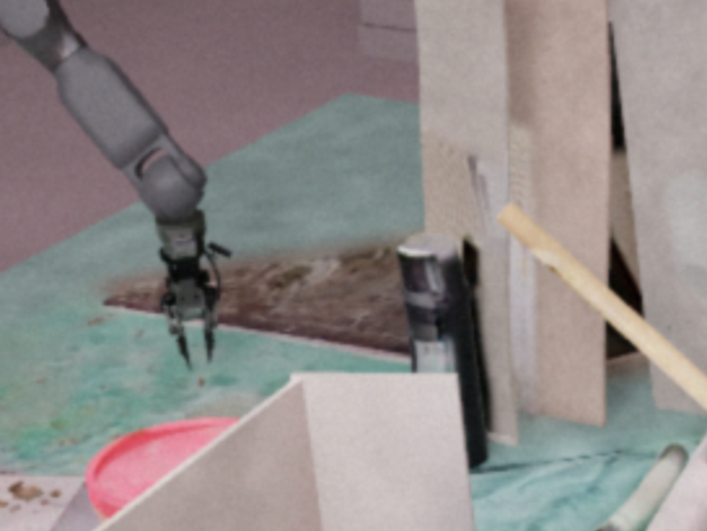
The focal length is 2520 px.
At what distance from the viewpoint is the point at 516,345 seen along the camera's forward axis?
12.041 ft

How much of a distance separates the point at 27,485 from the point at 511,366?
72.1cm

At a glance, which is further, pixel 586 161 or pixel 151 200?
pixel 151 200

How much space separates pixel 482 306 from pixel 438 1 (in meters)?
0.440

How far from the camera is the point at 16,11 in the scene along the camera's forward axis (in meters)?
3.763

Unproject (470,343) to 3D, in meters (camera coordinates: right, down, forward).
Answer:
(0.161, 0.108, 3.488)

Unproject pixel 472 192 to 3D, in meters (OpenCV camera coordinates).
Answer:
(0.165, -0.101, 3.491)

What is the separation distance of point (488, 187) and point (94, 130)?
65.7 centimetres

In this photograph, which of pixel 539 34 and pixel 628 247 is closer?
pixel 539 34

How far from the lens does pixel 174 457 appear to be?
3140mm

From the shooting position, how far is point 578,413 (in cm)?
363.9

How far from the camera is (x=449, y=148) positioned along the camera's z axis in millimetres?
3491

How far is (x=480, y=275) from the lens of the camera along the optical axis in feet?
11.572

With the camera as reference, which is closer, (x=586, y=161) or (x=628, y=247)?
(x=586, y=161)

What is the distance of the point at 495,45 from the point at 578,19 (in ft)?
0.449

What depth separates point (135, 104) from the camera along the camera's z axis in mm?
3766

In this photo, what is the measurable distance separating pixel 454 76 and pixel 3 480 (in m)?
0.888

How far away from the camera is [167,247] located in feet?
12.495

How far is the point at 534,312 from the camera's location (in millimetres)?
3633

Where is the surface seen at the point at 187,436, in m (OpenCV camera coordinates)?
(-0.210, 0.217, 3.187)

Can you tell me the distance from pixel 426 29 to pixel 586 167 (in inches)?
11.75
